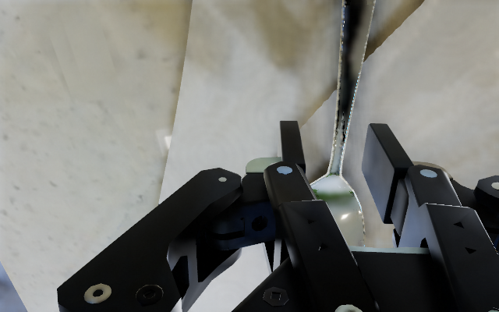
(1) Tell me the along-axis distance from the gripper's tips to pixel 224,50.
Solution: Estimated 26 mm.
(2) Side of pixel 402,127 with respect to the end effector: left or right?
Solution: Looks like right.
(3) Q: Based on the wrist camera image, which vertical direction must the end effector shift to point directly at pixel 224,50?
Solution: In the picture, up.
